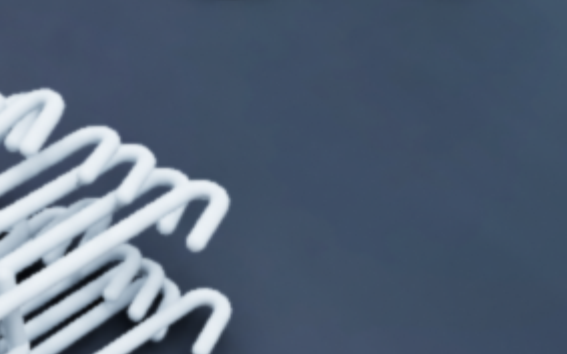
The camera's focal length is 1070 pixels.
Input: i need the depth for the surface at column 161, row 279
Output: Measured from the camera, the surface at column 161, row 279 is 214 millimeters away.
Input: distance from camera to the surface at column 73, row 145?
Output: The distance from the camera to the surface at column 73, row 145 is 200 millimeters.
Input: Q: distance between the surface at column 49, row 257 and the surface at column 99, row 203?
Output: The actual distance between the surface at column 49, row 257 and the surface at column 99, row 203 is close to 23 millimeters.
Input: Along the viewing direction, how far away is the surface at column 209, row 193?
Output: Seen from the camera, the surface at column 209, row 193 lies at a depth of 193 millimeters.
